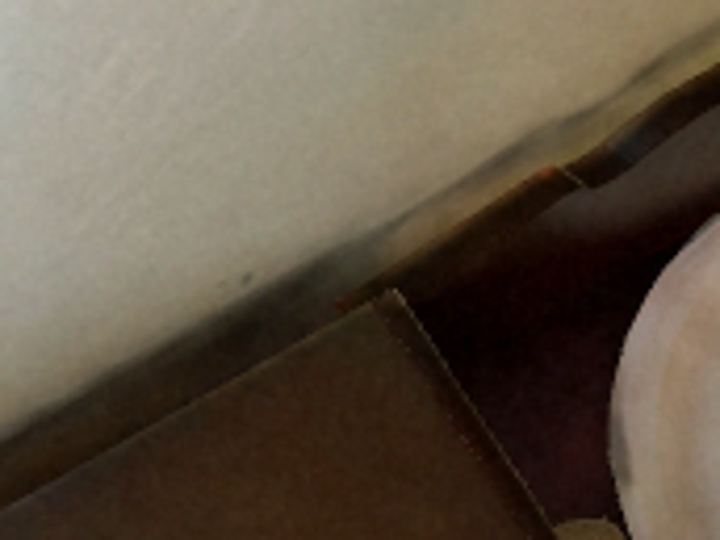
What's the z-distance of pixel column 311, row 445 from the camera?
1.56 m

What's the range from the camera to pixel column 537, row 537?
1.55 m

How much distance separates the camera from pixel column 713, row 328?
1.68 m

Give the depth of pixel column 634, row 270 relative to the camera.
1.72 m

